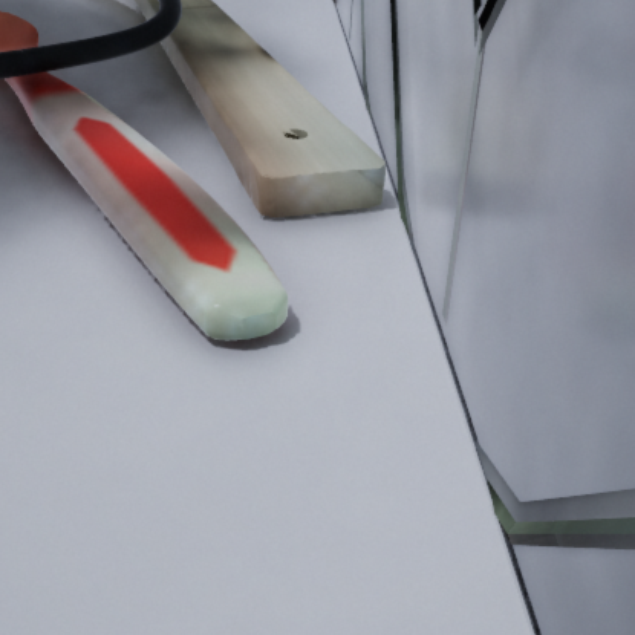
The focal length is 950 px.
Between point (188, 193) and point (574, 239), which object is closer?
point (574, 239)

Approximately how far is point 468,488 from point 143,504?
3.9 cm

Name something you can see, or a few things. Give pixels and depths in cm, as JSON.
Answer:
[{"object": "red-striped white utensil", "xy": [257, 302], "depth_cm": 13.6}, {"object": "wooden utensil", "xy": [300, 158], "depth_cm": 17.6}]

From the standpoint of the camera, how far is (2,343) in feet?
0.447

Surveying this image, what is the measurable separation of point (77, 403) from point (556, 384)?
0.064 metres

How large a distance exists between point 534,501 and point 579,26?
0.047 m

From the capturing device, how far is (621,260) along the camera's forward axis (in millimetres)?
75

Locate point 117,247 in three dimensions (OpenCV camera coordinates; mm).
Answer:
(-34, -12, 162)

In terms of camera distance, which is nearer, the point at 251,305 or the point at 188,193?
the point at 251,305

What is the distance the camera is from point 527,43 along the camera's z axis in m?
0.101

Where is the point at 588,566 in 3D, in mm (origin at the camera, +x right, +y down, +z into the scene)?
(24, 22, 82)

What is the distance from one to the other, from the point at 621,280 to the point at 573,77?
0.022 m

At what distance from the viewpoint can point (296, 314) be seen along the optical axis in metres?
0.146

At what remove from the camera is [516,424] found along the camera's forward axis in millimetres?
105

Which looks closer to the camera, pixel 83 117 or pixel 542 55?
pixel 542 55

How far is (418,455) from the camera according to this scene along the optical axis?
11.9 centimetres

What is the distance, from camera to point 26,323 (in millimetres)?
141

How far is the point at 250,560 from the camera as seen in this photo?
0.103 m
